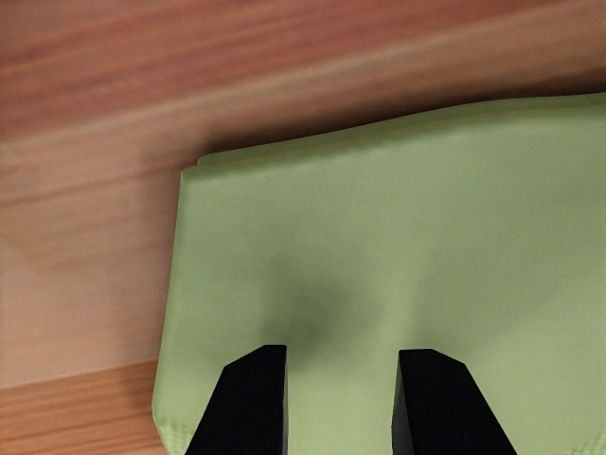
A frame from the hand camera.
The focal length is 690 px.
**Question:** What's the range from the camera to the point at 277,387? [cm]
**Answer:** 11.0 centimeters

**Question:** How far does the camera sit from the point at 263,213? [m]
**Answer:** 0.114 meters

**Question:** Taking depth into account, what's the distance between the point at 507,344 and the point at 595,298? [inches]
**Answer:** 0.7 inches

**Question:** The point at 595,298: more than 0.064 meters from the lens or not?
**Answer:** yes

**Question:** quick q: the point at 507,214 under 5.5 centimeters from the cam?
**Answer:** no

